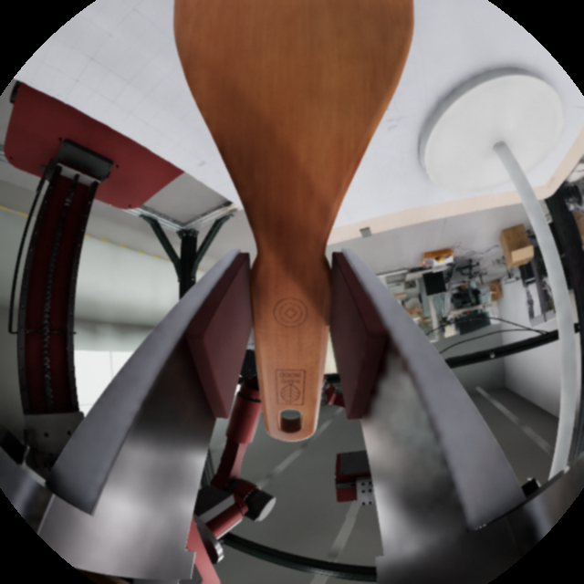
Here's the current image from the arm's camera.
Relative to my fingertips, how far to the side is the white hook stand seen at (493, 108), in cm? 18.3 cm right
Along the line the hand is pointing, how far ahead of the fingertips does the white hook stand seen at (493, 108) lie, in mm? Around 116 mm
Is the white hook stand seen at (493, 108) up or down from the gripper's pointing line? Up
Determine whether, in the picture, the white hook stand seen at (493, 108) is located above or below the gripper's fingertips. Above
